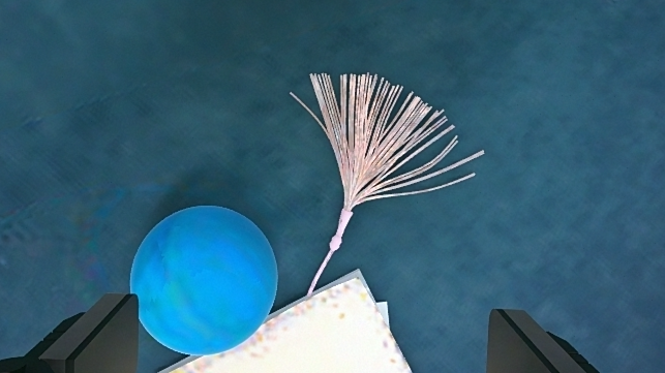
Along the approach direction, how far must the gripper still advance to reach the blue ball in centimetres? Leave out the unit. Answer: 7.2
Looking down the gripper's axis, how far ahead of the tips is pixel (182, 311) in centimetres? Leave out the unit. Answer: 7.2
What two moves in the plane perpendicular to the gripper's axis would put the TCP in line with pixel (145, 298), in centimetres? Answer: left by 6.7, down by 2.1
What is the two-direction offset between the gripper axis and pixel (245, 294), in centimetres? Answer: left by 2.6, down by 2.0
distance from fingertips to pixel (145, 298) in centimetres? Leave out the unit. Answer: 10.5
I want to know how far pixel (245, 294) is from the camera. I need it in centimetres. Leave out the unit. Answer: 22.3
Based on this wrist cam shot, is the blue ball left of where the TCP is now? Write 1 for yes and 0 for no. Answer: 1
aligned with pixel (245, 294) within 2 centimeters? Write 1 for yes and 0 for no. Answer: 0
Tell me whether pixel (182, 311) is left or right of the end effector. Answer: left
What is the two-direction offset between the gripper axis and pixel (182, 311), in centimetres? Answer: left by 5.0, down by 2.4
